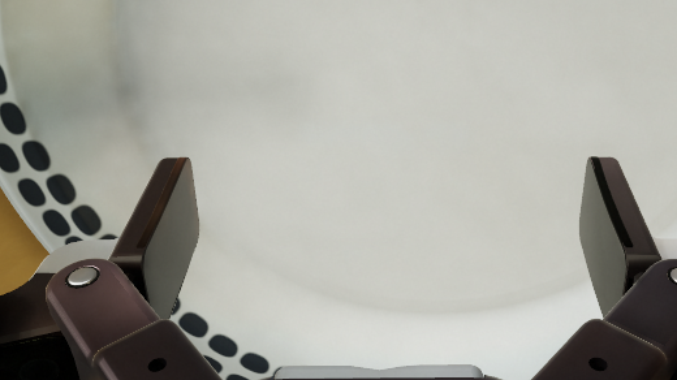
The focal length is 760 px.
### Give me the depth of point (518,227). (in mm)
241 mm.

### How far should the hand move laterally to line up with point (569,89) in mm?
Estimate: 51 mm to the right.

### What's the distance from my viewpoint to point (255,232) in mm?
I'd estimate 241 mm.

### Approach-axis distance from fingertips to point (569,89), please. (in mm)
40 mm ahead.

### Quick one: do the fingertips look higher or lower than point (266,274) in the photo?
In the photo, the fingertips appear higher than point (266,274).

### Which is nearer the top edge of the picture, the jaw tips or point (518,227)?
The jaw tips are nearer the top of the picture than point (518,227).

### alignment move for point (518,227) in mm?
Correction is 40 mm to the right and 51 mm down.

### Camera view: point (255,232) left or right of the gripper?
That's left.

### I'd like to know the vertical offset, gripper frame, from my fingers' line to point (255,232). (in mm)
Go 52 mm down.

